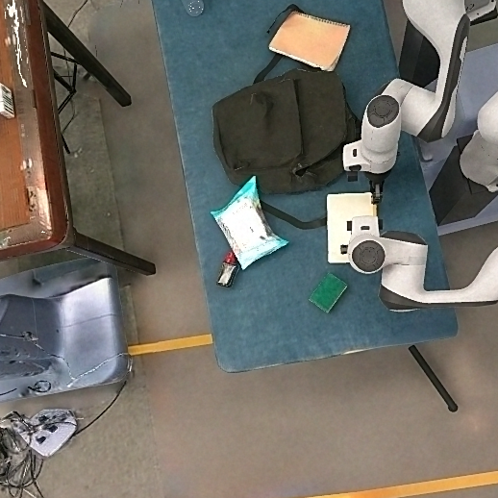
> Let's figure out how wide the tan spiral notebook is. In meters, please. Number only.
0.21
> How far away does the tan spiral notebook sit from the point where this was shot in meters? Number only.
1.33
